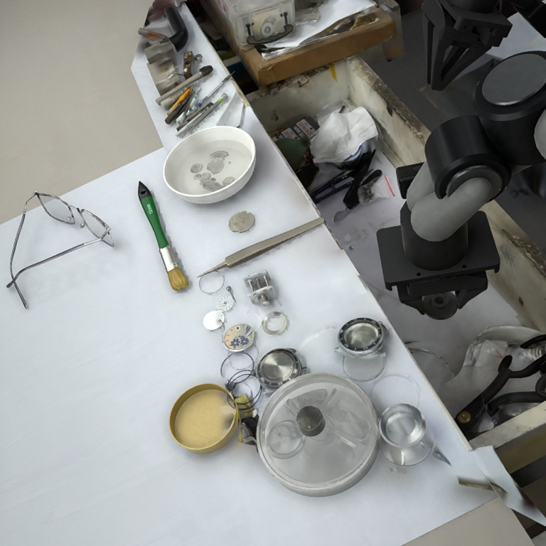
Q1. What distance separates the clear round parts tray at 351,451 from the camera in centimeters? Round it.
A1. It's roughly 47 centimeters from the lens.

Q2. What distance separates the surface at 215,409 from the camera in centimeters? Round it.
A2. It's roughly 54 centimeters from the lens.

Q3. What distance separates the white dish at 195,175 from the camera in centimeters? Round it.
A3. It's roughly 70 centimeters from the lens.

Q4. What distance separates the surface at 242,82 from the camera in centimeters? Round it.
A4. It's roughly 99 centimeters from the lens.

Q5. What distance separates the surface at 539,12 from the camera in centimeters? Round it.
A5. It's roughly 70 centimeters from the lens.

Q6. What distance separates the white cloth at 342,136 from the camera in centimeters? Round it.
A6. It's roughly 90 centimeters from the lens.

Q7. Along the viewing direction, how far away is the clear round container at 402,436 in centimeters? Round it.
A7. 46 centimeters from the camera.

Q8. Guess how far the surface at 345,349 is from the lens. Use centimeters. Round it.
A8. About 53 centimeters.

